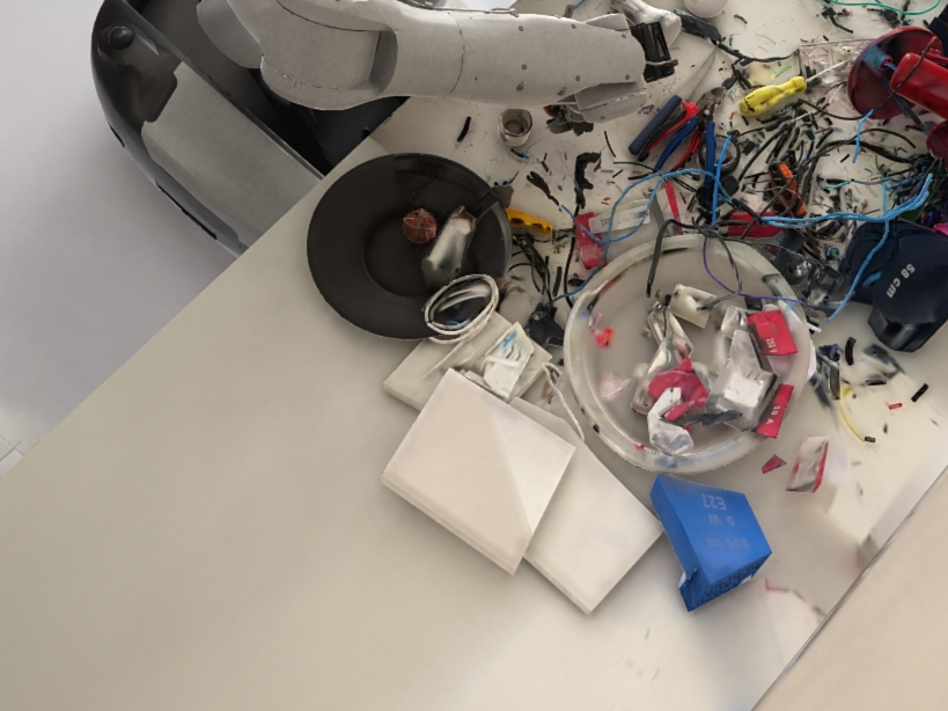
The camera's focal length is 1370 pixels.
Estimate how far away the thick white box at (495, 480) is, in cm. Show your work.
Physical size ≈ 17.7 cm
Opposite edges: (412, 427), (544, 511)
Apparent size = √((544 − 412)² + (511 − 427)²) = 156 px
Depth = focal length × physical size ÷ apparent size = 1370 × 17.7 ÷ 156 = 155.4 cm
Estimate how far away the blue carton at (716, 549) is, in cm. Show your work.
Physical size ≈ 13.3 cm
Opposite edges: (689, 480), (732, 588)
Apparent size = √((732 − 689)² + (588 − 480)²) = 116 px
Depth = focal length × physical size ÷ apparent size = 1370 × 13.3 ÷ 116 = 157.1 cm
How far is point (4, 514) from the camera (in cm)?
153.3
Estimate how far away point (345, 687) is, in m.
1.519
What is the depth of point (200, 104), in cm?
235.3
